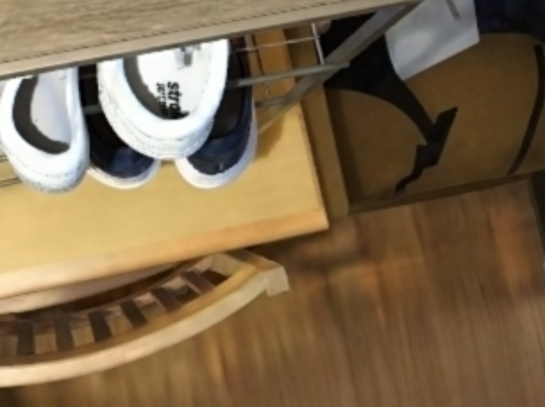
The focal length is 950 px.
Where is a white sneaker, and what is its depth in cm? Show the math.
Position in the image: (38, 156)
Endpoints: (0, 140), (87, 127)
Apparent size = sqrt((87 - 0)^2 + (140 - 127)^2) = 88 px
True size: about 7.1 cm
Depth = focal length * true size / apparent size = 950 * 7.1 / 88 = 76.6 cm
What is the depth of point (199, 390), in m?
2.001
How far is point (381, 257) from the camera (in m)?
2.131
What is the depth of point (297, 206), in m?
1.328
